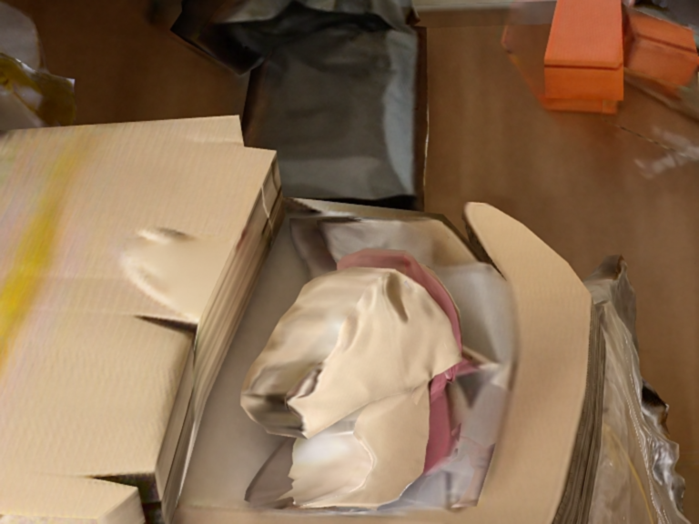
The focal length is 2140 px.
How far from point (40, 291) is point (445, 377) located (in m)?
0.374

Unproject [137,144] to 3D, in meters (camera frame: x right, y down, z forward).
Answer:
(-0.206, -0.115, 2.078)

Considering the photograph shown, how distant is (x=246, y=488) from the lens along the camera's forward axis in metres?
1.846

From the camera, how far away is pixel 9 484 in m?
1.758

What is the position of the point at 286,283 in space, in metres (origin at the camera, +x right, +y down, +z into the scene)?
(-0.060, 0.020, 2.035)

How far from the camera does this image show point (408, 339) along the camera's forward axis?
1.845m

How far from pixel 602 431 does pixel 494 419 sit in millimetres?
118

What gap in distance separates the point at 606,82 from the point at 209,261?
152.7 cm

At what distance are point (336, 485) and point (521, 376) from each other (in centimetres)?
23.0

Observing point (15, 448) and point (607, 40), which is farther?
point (607, 40)

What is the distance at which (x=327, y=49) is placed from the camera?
3.474 meters

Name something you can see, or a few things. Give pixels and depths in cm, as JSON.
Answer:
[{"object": "orange box", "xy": [585, 67], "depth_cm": 333.3}]

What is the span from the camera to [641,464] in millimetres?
2009

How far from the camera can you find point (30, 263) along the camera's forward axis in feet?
6.434

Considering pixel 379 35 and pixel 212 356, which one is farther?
pixel 379 35

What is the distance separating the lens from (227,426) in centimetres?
190.3

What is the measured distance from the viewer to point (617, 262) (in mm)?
2204

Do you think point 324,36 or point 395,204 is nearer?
point 395,204
